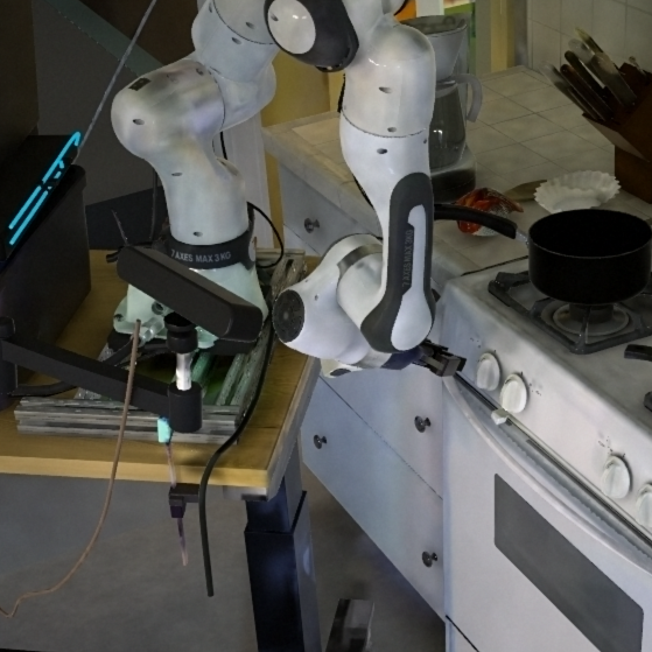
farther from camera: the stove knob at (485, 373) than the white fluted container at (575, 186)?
No
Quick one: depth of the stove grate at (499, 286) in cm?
233 cm
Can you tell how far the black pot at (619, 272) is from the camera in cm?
217 cm
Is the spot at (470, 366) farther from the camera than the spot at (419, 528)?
No
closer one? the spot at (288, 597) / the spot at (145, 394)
The spot at (145, 394)
